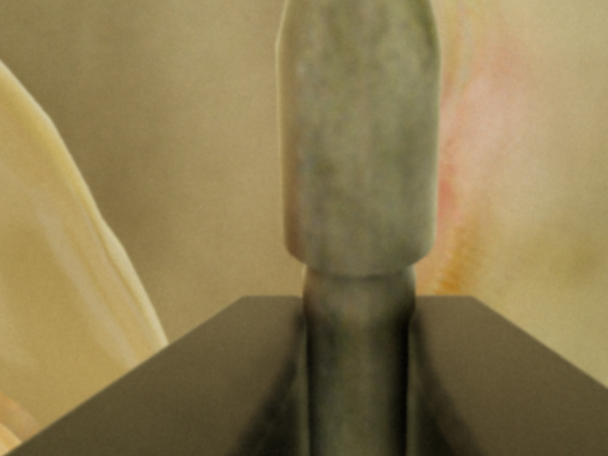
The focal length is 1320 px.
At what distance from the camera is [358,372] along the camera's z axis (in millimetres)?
72

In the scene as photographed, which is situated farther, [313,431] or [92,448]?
[313,431]

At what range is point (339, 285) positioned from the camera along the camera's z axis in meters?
0.070

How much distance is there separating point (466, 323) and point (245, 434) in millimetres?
20

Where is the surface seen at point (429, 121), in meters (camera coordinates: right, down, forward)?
(0.006, -0.005, 0.066)

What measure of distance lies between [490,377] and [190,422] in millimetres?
15

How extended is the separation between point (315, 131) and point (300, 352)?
0.038 ft

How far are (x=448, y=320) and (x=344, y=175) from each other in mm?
11

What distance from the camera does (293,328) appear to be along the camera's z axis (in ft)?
0.230

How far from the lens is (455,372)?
0.062m

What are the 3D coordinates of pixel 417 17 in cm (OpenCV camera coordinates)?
(0.5, -1.0, 6.3)

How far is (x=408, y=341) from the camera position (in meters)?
0.073

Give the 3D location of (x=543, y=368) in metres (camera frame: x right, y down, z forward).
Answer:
(0.012, 0.007, 0.063)

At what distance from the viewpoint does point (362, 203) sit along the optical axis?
0.066 metres

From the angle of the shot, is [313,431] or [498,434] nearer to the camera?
[498,434]

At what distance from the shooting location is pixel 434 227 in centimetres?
7.0

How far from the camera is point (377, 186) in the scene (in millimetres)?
66

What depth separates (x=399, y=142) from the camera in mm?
65

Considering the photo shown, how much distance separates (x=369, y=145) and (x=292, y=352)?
0.036ft
